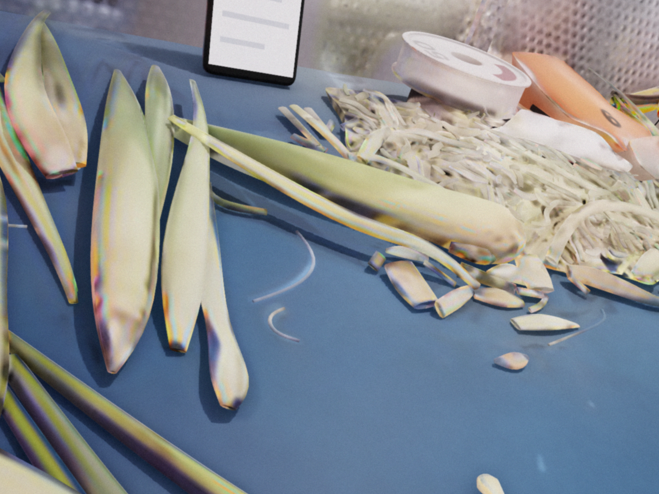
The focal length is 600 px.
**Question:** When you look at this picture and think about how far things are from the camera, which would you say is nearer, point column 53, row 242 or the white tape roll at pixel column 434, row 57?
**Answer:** Point column 53, row 242 is closer.

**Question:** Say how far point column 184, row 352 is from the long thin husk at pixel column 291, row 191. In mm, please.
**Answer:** ~115 millimeters

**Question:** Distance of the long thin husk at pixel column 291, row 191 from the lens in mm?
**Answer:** It's 299 millimeters away.

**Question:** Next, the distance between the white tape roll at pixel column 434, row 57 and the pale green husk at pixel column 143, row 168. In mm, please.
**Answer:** That's roughly 269 millimeters.

